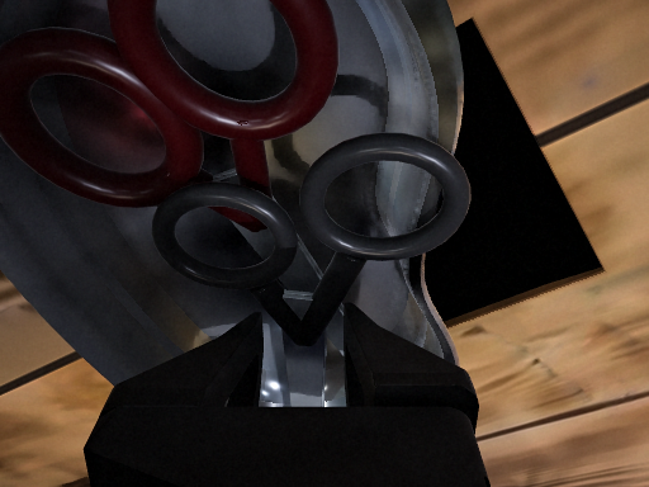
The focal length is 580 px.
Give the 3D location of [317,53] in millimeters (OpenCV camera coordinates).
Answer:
(-1, -38, 116)

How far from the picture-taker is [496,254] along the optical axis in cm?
23.8

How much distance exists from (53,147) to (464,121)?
0.704 feet

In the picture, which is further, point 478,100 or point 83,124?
point 478,100

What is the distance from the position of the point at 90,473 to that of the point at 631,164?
0.533ft

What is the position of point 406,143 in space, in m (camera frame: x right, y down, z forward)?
(0.017, -0.020, 0.119)

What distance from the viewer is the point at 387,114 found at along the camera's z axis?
0.503 ft

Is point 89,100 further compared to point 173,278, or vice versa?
point 173,278

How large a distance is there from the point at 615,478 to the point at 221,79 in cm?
32.7

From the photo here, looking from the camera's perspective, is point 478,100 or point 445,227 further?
point 478,100

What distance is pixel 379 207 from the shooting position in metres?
0.174

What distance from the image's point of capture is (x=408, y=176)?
0.472 feet

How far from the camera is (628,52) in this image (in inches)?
5.77

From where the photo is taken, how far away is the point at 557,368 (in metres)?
0.254

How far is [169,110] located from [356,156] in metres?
0.042

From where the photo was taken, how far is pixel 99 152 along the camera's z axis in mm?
165

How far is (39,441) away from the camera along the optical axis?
0.310 meters
